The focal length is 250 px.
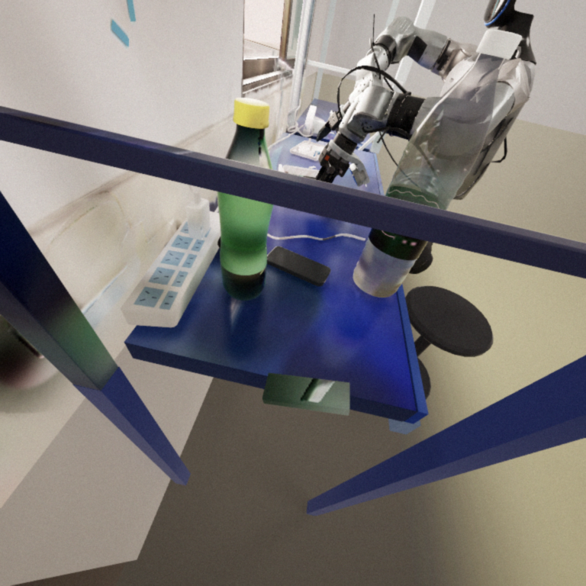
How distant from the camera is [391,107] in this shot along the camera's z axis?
1.350 feet

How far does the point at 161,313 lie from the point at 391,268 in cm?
32.1

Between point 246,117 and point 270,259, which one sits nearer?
point 246,117

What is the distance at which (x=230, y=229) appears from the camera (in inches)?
11.06

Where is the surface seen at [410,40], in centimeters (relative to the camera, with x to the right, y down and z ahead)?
(29.4, -63.4, 62.8)

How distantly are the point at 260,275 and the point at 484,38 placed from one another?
331 millimetres

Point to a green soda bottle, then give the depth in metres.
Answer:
[239, 236], 0.285 metres

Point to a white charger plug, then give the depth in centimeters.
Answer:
(198, 230), 38.9 centimeters

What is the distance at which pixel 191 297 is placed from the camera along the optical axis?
1.179 feet

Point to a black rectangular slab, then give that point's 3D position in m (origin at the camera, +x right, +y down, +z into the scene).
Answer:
[321,272], at (0.050, -0.037, 0.436)

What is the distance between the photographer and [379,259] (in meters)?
0.38

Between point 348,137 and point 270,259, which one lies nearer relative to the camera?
point 270,259

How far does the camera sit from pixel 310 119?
104.9 cm

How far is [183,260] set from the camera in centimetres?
36.8

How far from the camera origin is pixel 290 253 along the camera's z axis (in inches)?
18.02

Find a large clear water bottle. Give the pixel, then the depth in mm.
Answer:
(442,142), 272 mm

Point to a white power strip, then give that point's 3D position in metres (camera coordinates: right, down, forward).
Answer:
[178,262], at (-0.166, -0.045, 0.364)

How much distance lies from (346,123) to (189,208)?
1.149 ft

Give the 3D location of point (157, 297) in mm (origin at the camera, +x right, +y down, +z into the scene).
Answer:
(-171, 6, 315)

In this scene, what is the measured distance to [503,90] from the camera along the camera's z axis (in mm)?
409

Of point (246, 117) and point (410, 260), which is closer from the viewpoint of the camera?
point (246, 117)

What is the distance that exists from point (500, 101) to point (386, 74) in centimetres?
18.8

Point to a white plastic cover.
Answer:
(307, 149)
